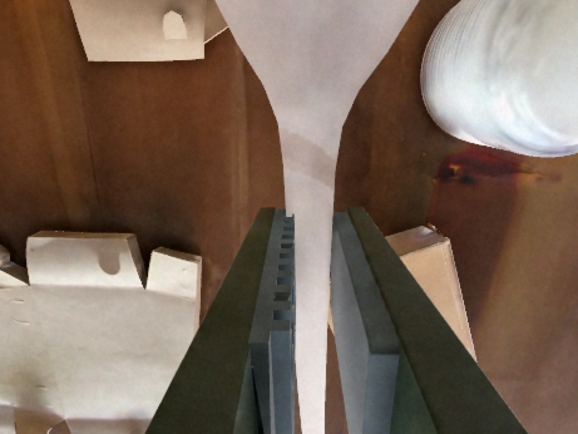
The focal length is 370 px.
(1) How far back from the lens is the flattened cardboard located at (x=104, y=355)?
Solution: 32.7 centimetres
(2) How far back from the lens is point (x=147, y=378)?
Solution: 33.4 centimetres
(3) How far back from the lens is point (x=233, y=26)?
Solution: 6.5 centimetres
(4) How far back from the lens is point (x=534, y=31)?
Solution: 15.7 centimetres
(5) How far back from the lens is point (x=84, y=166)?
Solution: 29.6 centimetres
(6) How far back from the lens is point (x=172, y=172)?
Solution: 29.4 centimetres
